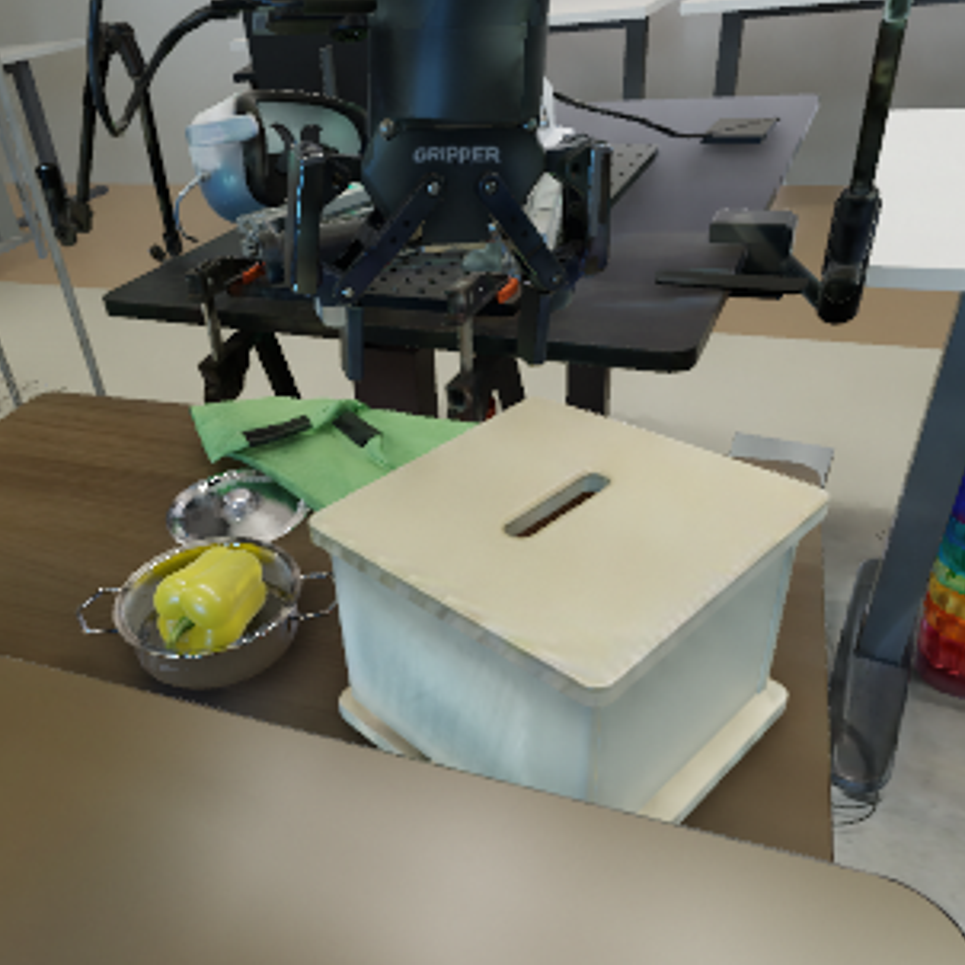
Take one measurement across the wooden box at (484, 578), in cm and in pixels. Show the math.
Real size ≈ 20.1 cm
Opposite edges: (310, 535), (772, 650)
Size in pixels = √((772 − 310)² + (650 − 535)²) = 476 px
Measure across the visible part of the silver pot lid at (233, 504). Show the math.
Real size ≈ 9.1 cm
Opposite edges: (170, 507), (303, 501)
Size in pixels = √((303 − 170)² + (507 − 501)²) = 133 px
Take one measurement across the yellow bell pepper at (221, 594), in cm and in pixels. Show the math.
Real size ≈ 6.1 cm
Opposite edges: (156, 611), (265, 584)
Size in pixels = √((265 − 156)² + (611 − 584)²) = 112 px
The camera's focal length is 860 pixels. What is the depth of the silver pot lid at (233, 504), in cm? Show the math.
Distance from the camera = focal length × real size / size in pixels = 860 × 9.1 / 133 = 58.8 cm
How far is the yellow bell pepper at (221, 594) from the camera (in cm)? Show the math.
Distance from the camera = focal length × real size / size in pixels = 860 × 6.1 / 112 = 46.8 cm
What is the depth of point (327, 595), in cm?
49.4
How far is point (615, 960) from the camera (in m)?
0.179
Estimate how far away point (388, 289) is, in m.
0.800
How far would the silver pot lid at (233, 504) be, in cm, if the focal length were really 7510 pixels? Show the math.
Distance from the camera = focal length × real size / size in pixels = 7510 × 9.1 / 133 = 513.8 cm
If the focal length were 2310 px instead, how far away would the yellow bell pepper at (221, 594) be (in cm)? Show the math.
Distance from the camera = focal length × real size / size in pixels = 2310 × 6.1 / 112 = 125.8 cm
